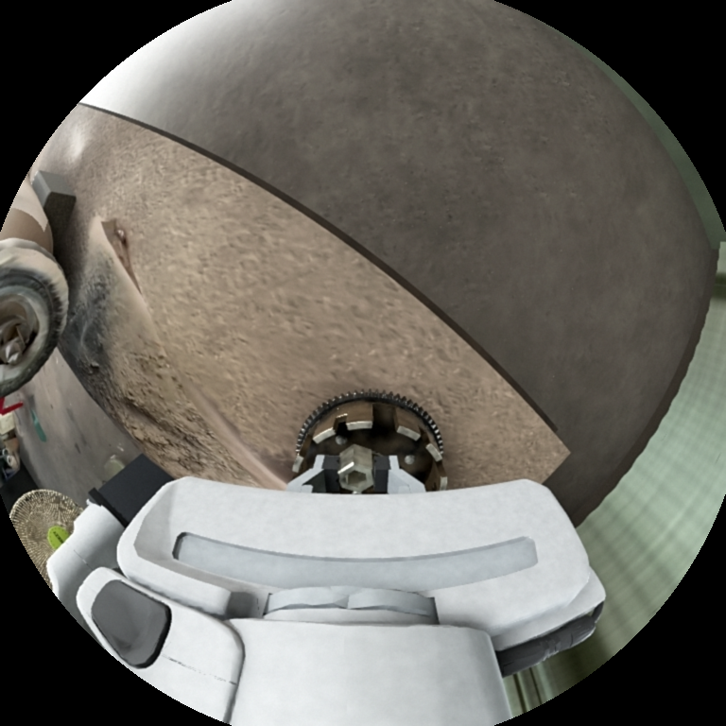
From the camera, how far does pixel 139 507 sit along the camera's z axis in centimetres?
40.3

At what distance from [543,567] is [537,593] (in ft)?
0.041

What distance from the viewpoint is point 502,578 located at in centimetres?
6.1

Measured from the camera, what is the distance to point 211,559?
70mm

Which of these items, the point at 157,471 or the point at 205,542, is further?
the point at 157,471

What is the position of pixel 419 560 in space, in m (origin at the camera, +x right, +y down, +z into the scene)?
(0.021, 0.072, 0.077)

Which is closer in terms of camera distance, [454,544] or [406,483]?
[454,544]

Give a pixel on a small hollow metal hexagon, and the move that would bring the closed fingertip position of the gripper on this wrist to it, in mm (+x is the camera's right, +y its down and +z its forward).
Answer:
(353,479), offset (-2, 7, -11)

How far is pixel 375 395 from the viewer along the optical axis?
183mm

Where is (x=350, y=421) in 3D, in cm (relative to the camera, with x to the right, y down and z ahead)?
(-0.8, 3.4, 15.4)

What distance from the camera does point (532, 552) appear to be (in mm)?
70

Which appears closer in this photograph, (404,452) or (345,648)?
(345,648)

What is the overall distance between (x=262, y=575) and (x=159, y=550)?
43 millimetres

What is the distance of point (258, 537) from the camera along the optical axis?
0.083m

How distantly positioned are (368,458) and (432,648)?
12.5 cm

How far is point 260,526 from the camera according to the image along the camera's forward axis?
0.292ft

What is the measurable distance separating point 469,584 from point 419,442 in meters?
0.124

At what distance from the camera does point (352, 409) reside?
0.558 feet
